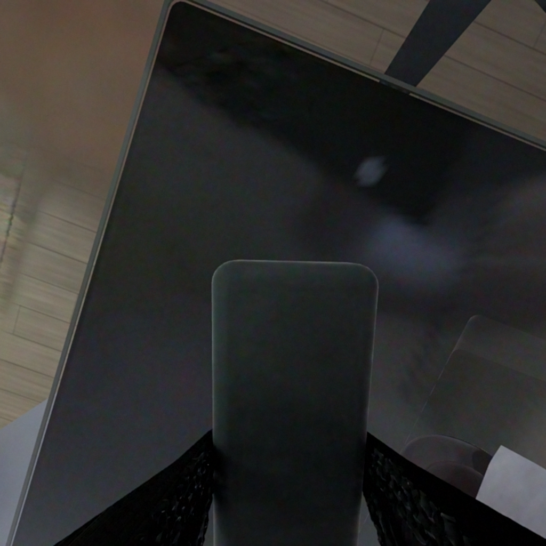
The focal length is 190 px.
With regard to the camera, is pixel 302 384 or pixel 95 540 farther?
pixel 302 384

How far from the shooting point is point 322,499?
80mm

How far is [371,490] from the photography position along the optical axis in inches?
3.08

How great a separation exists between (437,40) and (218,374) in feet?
1.139

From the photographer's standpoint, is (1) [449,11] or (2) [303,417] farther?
(1) [449,11]

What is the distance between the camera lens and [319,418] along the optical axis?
0.076 meters

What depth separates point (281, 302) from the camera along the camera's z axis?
0.235 feet

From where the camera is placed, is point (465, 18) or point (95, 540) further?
point (465, 18)

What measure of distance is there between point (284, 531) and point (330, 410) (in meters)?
0.058

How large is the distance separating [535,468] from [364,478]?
91 millimetres

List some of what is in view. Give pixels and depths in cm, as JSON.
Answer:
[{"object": "dark green rectangular case", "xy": [300, 365], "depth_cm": 7.4}]

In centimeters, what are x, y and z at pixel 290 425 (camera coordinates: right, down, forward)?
(0.7, 6.0, 7.7)

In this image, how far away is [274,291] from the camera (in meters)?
0.071

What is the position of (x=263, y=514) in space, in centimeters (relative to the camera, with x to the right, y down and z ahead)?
(-0.4, 10.0, 8.0)

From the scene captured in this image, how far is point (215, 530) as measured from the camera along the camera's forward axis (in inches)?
3.33

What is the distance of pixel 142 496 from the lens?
0.053 metres

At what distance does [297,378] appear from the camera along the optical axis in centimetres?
7.5

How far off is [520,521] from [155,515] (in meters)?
0.171
